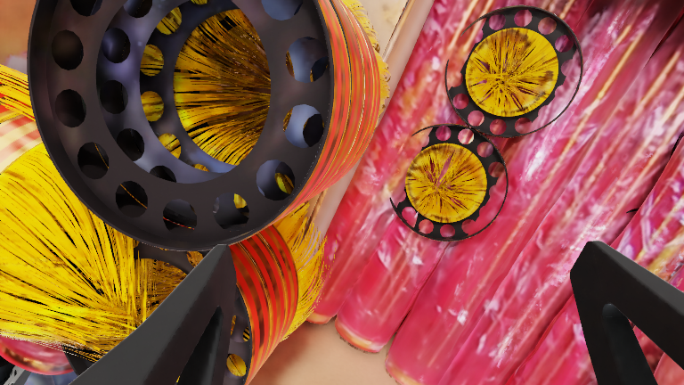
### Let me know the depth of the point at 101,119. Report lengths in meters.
0.226 meters.

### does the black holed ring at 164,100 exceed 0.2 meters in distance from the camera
Yep.

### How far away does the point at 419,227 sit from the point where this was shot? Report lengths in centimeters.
60.5 centimeters.

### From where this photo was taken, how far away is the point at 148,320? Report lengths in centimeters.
7.9 centimeters.

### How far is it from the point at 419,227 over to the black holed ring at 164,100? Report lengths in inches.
16.0 inches.

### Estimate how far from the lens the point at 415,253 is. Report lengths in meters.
0.612 meters.

